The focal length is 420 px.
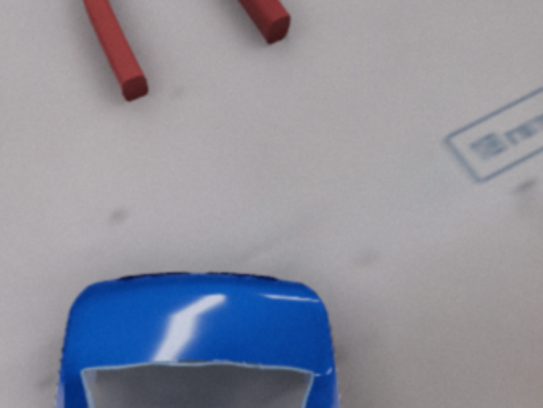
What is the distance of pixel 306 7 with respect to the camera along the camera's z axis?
128mm

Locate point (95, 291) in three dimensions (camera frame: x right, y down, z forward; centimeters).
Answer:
(-2.9, 1.4, 6.5)

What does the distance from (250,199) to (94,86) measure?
52 millimetres

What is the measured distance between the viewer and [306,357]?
2.62 inches

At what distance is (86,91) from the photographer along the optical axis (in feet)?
0.353

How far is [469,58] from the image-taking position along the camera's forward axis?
0.420ft

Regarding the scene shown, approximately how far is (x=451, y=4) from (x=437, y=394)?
0.348ft

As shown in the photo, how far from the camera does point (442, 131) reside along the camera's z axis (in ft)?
0.387

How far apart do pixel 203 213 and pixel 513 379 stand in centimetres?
7.6

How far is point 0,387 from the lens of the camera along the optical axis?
0.079 metres

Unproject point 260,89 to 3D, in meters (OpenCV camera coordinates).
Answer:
(-0.004, -0.030, 0.116)

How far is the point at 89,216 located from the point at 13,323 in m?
0.029

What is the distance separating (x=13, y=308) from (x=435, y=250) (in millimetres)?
98

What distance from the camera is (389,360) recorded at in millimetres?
94

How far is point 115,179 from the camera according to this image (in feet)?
0.328

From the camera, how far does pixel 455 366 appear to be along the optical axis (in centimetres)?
9.6

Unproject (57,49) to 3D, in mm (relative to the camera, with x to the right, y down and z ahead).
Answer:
(-59, -42, 111)
